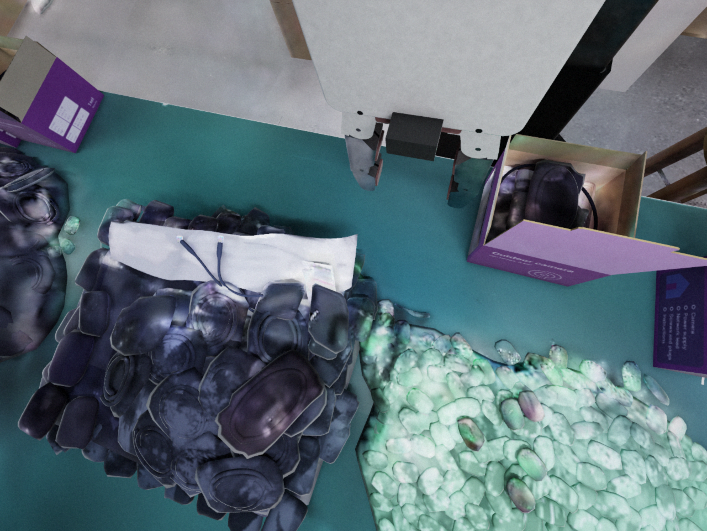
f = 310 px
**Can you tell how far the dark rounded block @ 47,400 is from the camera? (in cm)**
47

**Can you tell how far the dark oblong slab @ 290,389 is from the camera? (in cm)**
40

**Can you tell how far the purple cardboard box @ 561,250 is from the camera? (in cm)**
38

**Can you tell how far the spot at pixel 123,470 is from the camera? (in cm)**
47

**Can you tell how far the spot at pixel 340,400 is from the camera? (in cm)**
51

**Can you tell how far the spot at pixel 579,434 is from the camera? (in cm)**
46

